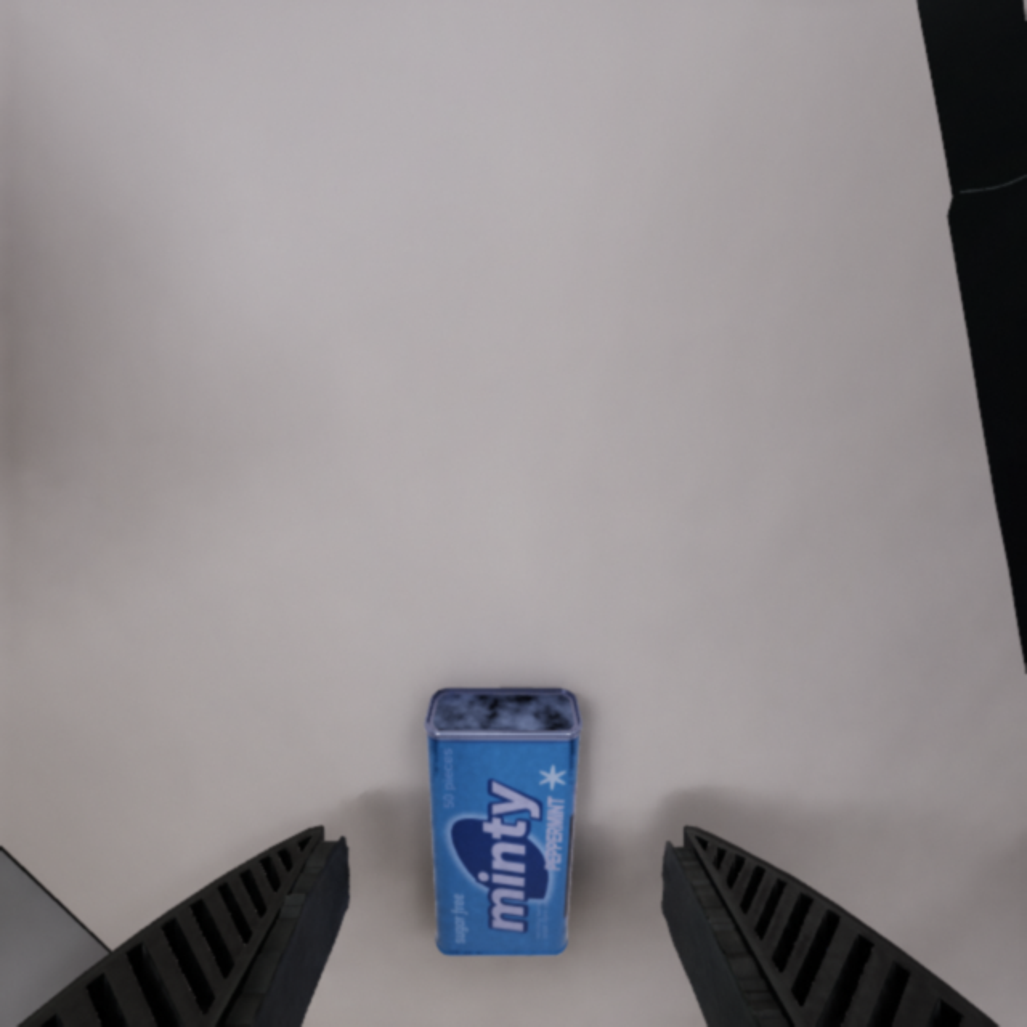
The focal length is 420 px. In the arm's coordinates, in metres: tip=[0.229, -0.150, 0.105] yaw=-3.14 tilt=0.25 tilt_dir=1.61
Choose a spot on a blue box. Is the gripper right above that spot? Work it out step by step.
Blue box: at (515, 820)
Where the gripper would land: (505, 833)
Error right in the picture ≈ 0.002 m
Error up in the picture ≈ 0.005 m
Picture right, in the arm's axes = (cos(yaw), sin(yaw)) = (cos(-3.14), sin(-3.14)) = (-1.000, -0.002)
Picture up, in the arm's axes = (-sin(yaw), cos(yaw)) = (0.002, -1.000)
Move = error right * picture right + error up * picture up = 0.002 * (-1.000, -0.002) + 0.005 * (0.002, -1.000) = (-0.002, -0.005) m
Target = tip + move = (0.229, -0.150) + (-0.002, -0.005) = (0.227, -0.155) m
Distance to move = sqrt((-0.002)^2 + (-0.005)^2) = 0.005 m
Lined up (within 0.02 m)? 0.005 < 0.02, so yes
